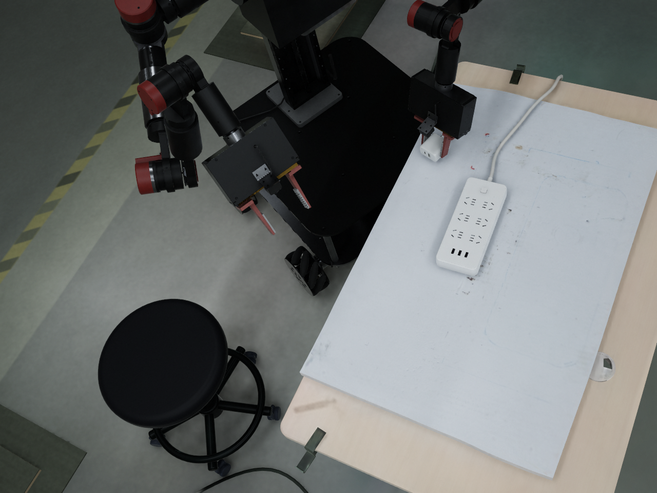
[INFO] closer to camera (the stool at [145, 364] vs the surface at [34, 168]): the stool at [145, 364]
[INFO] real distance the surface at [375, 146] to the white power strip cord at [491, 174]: 0.58 metres
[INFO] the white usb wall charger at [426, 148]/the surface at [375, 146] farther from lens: the surface at [375, 146]
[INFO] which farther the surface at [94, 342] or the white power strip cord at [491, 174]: the surface at [94, 342]
